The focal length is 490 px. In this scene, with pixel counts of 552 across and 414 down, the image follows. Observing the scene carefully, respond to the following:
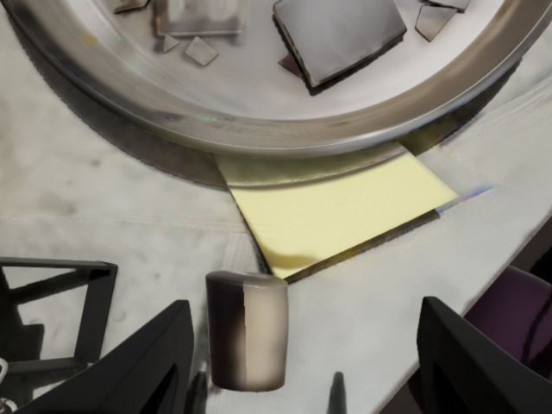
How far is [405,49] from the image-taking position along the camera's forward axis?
19.9 cm

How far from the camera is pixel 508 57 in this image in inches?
6.89

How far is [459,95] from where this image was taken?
0.177 metres

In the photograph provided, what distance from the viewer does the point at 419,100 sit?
0.621 feet

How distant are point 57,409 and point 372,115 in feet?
0.516

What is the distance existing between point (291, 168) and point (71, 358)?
12.2 cm

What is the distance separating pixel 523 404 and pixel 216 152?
14.0cm

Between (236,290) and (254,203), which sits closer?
(236,290)

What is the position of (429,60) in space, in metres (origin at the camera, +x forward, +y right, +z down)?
(0.199, 0.064, -0.061)

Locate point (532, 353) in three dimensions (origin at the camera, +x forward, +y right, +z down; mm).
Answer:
(628, 339, 193)

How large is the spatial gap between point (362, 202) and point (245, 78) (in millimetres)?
71

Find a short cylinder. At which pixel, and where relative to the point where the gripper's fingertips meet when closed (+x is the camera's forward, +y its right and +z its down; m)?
(258, 350), offset (0.066, -0.013, 0.027)

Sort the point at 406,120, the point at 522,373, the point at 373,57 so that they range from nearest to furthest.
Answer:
1. the point at 522,373
2. the point at 406,120
3. the point at 373,57

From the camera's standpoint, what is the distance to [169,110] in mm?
195

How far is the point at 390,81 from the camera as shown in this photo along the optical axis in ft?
0.656

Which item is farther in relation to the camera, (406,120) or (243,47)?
(243,47)

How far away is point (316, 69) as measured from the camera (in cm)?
19.5

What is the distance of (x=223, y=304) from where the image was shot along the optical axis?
0.598 feet
